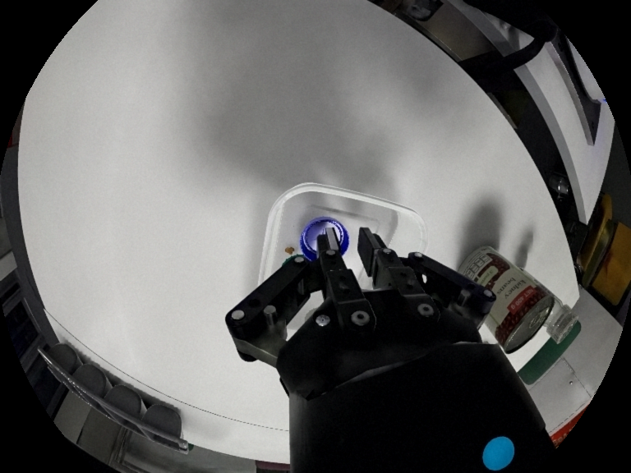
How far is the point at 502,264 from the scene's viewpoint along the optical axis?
0.175m

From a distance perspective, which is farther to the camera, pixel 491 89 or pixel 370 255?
pixel 491 89

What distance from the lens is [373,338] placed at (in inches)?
2.85

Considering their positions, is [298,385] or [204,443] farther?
[204,443]

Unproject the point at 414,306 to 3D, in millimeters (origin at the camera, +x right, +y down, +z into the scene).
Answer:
(37, 26, 75)

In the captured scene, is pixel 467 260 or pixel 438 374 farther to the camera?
pixel 467 260

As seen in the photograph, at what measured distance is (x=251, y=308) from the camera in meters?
0.085

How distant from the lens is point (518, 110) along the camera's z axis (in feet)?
1.216

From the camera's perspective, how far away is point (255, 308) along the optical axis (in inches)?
3.36

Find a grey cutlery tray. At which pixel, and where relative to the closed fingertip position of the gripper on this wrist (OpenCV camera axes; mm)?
[166,431], offset (-408, 500, 144)

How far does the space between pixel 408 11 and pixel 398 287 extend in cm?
34.3

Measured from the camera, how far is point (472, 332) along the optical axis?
0.223 feet

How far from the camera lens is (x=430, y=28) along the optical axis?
0.974 feet

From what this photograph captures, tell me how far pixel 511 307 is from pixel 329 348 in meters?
0.189

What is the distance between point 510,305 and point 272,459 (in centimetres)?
123.8

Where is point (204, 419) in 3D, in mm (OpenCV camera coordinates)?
(-302, 500, 405)

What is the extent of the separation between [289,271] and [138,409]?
2.198 ft

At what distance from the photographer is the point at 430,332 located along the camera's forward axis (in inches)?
2.83
